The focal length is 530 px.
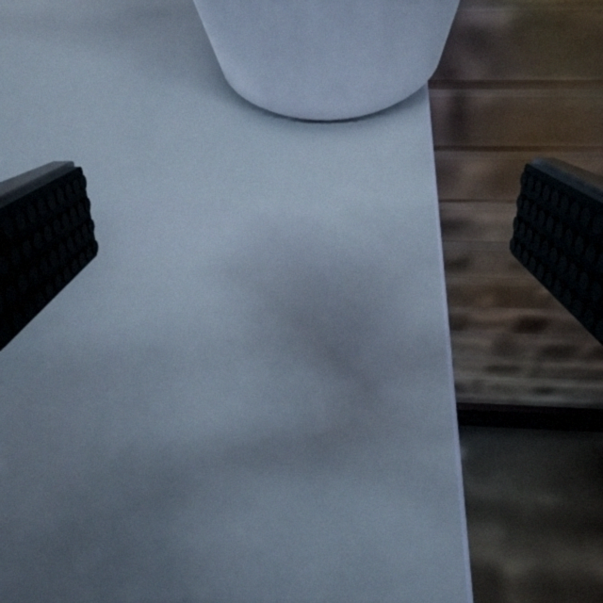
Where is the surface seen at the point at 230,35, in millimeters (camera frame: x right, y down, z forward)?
(-22, -83, 166)

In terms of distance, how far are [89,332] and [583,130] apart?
39.8 cm

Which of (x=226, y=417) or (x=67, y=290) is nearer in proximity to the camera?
(x=226, y=417)

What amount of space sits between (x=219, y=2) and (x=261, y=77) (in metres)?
0.026

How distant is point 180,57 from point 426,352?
6.27 inches

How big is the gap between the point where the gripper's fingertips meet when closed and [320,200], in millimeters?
37

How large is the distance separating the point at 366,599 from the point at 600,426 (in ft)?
2.926

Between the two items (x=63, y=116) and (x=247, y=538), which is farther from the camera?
(x=63, y=116)

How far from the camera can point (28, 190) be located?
0.307 ft

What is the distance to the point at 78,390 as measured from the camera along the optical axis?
136 millimetres

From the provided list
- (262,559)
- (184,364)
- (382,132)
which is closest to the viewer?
(262,559)

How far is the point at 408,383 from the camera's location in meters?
0.132

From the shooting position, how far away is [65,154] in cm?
18.7

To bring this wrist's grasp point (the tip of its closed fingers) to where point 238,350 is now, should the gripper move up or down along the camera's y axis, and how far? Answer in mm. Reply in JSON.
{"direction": "down", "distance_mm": 40}

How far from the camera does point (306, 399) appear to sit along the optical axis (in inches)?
5.17

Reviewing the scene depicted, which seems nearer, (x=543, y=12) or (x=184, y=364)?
(x=184, y=364)

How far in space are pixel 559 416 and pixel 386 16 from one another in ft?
2.707

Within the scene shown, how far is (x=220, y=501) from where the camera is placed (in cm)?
11.9

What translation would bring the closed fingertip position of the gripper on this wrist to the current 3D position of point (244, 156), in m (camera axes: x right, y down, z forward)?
(-0.020, -0.022, 0.049)

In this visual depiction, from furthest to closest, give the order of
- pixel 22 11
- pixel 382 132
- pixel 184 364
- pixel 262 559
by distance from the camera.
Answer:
pixel 22 11
pixel 382 132
pixel 184 364
pixel 262 559

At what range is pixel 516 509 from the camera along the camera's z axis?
818 mm

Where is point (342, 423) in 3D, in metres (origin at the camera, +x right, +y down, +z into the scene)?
(0.010, 0.029, 0.128)

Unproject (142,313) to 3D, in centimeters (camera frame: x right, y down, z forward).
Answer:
(-4.4, 0.3, 14.8)

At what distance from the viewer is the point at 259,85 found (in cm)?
17.8

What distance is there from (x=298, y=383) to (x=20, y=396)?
2.81 inches

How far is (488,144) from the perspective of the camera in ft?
1.377

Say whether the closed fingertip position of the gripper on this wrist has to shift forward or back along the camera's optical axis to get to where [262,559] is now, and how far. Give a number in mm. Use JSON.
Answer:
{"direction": "back", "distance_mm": 20}
